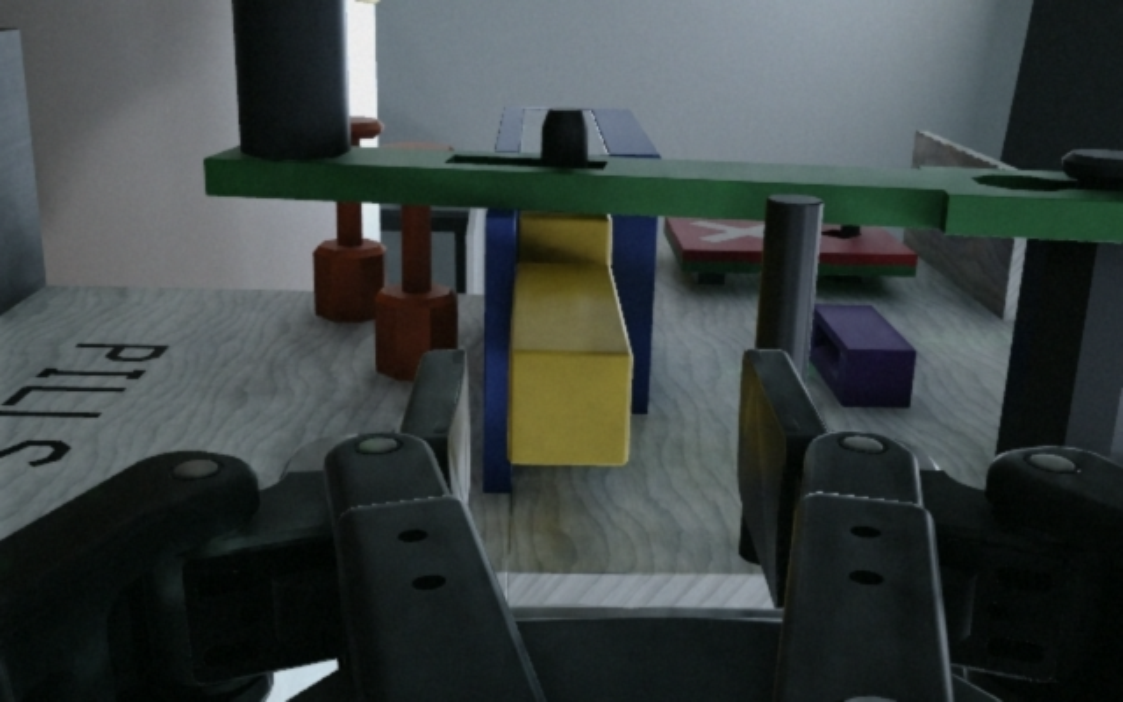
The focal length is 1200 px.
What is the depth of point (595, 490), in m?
0.26
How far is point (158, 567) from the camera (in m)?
0.12
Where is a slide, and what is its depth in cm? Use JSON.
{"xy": [569, 299], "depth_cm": 22.3}
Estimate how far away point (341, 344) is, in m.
0.36
